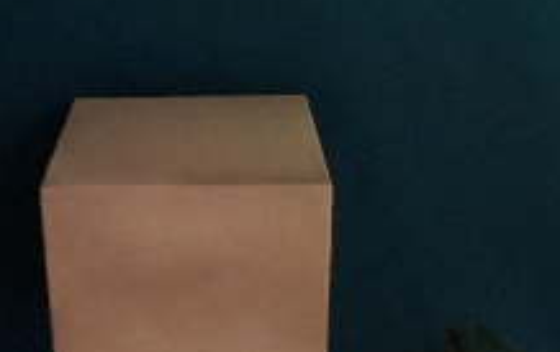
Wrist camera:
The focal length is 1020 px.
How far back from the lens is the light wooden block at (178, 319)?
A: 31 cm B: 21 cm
B

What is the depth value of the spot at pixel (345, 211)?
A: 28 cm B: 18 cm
A

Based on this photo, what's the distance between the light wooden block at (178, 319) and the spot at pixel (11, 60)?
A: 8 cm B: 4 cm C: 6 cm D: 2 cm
A

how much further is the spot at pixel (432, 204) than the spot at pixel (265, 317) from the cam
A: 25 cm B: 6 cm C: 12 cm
B

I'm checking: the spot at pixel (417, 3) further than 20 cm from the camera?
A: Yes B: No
A

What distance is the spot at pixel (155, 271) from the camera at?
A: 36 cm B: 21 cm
B

